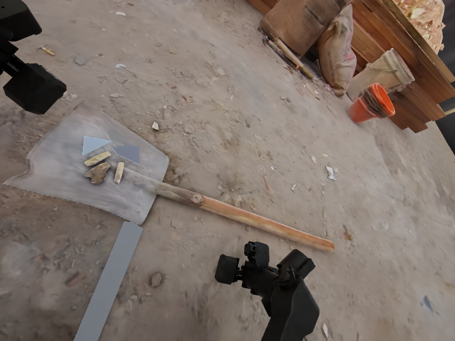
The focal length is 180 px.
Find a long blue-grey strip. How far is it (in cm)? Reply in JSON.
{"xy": [95, 327], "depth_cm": 36.4}
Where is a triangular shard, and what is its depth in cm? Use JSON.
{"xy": [92, 141], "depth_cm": 43.0}
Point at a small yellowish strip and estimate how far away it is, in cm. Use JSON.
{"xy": [101, 155], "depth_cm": 43.5}
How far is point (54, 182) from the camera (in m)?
0.360
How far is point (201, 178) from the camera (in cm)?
61.3
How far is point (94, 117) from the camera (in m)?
0.449
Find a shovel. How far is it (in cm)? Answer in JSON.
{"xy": [63, 177], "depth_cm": 37.4}
